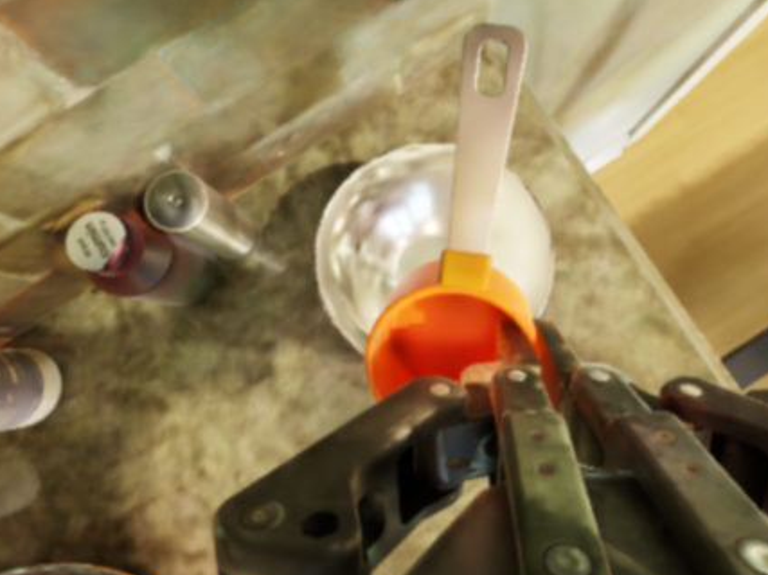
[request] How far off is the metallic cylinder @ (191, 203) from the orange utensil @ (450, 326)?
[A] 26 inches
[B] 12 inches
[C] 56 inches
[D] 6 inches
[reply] [D]
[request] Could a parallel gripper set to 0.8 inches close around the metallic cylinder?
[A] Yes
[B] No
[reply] [B]
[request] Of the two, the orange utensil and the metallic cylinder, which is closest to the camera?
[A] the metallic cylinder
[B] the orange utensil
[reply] [B]
